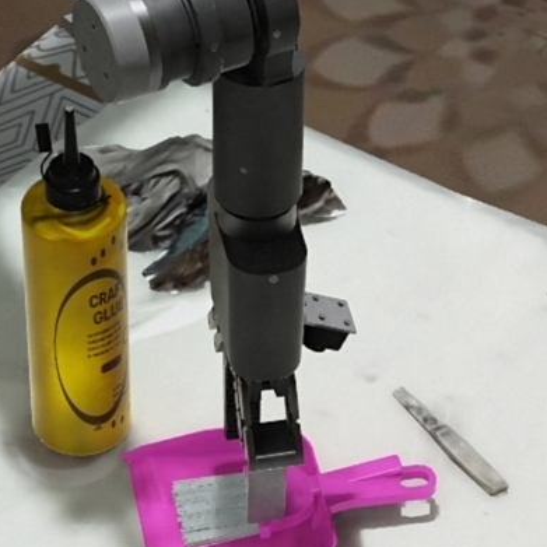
- The surface at x=158, y=225: how much farther than the surface at x=273, y=165, in m?
- approx. 0.39 metres
- Camera-to-surface at x=114, y=266 range, in m?
- approx. 1.59 metres
- What's the z-distance of the surface at x=270, y=242 from the camera, in m?
- approx. 1.47 metres
